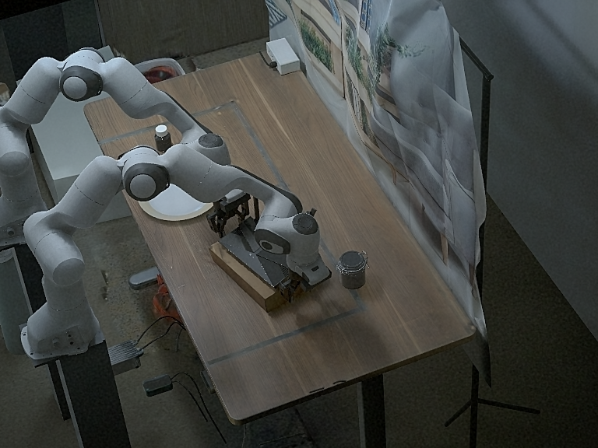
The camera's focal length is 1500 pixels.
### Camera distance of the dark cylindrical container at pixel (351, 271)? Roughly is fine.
4.3 metres

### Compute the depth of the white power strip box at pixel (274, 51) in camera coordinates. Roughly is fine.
5.1 metres

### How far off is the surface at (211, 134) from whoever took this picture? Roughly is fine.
4.3 metres

